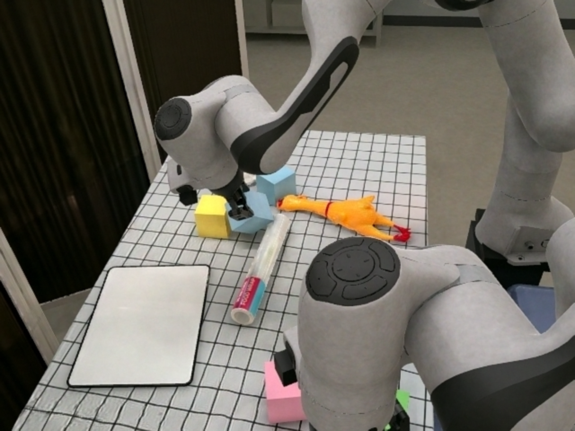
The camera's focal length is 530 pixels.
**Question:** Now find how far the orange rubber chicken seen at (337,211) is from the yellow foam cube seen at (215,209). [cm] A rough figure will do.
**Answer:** 28cm

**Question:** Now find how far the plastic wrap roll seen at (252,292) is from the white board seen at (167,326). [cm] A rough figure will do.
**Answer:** 18cm

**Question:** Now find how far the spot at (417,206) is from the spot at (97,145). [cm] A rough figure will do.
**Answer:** 94cm

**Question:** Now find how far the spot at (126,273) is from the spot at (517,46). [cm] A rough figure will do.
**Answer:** 88cm

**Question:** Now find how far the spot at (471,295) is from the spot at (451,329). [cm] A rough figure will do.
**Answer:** 3cm

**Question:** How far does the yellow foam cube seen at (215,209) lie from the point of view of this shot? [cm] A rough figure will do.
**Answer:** 122cm

